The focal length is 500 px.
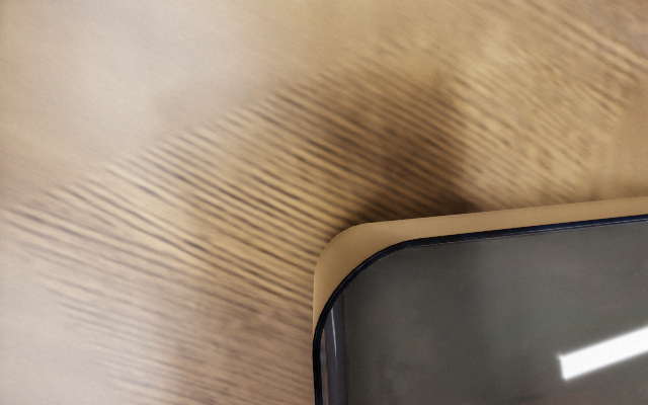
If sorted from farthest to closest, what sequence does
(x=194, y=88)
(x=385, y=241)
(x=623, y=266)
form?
(x=623, y=266) > (x=194, y=88) > (x=385, y=241)

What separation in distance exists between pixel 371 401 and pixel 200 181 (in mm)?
82

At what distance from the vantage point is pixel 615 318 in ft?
0.518

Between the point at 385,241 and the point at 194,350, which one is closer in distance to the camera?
the point at 385,241

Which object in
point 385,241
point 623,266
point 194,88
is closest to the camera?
point 385,241

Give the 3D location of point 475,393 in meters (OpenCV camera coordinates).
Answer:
(0.047, 0.060, 0.156)

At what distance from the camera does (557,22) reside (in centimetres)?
14.1

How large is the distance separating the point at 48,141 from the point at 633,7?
16.5 centimetres

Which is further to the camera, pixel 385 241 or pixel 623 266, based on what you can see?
pixel 623 266

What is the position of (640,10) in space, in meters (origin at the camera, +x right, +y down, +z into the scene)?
(0.092, -0.056, 0.144)

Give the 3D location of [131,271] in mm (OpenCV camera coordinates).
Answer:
(-53, 19, 137)

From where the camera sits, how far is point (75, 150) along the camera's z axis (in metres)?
0.127

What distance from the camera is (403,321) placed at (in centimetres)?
14.5

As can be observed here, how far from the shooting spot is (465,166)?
146 mm

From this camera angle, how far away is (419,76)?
138 millimetres

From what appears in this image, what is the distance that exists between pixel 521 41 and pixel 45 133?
0.130 m

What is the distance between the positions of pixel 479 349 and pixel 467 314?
0.013m

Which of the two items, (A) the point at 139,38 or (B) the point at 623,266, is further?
(B) the point at 623,266

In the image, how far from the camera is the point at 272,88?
132mm

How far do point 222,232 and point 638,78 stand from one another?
0.131 m

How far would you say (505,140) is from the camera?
0.480 feet

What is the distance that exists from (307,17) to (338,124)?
2.9 cm

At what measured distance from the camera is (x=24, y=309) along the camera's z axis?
0.135m
